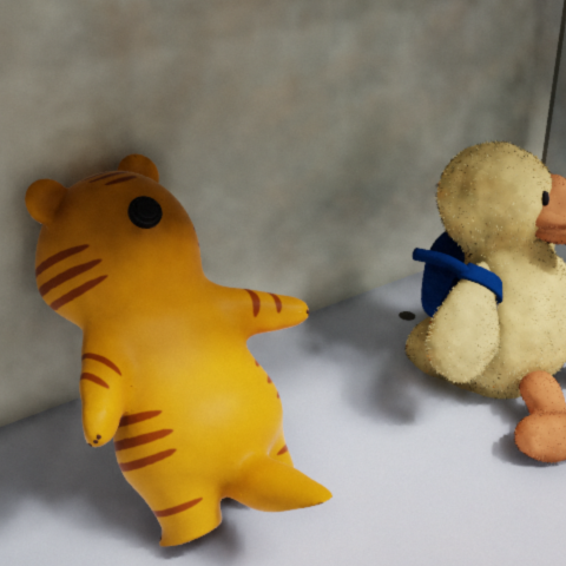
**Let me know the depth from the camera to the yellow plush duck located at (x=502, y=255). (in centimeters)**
38.1 cm

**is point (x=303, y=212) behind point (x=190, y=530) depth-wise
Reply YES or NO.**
YES

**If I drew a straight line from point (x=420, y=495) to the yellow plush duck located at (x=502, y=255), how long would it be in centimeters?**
10.5 cm

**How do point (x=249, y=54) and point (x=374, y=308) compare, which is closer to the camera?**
point (x=249, y=54)

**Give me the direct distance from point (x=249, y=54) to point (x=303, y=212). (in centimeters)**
9.0 cm

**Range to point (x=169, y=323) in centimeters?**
32.1 cm

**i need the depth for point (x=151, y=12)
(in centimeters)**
34.3 cm

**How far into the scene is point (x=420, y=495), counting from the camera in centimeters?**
35.5 cm

